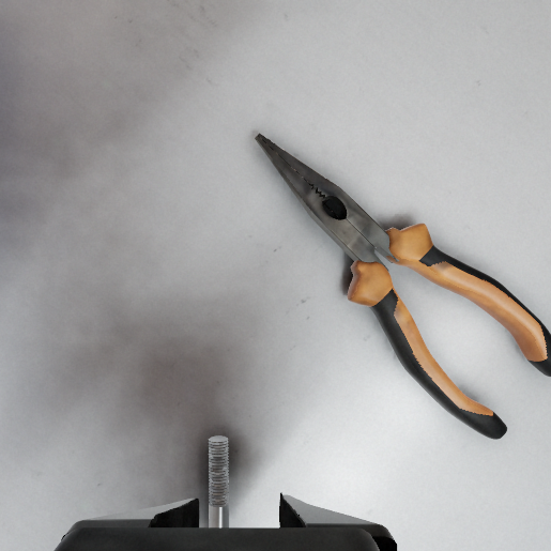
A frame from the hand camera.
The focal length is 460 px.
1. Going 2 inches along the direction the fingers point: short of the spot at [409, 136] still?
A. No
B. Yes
A
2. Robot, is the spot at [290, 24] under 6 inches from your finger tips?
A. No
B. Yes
A
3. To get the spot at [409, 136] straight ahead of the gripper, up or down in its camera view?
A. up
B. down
A
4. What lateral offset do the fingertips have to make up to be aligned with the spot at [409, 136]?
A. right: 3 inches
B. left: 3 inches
A
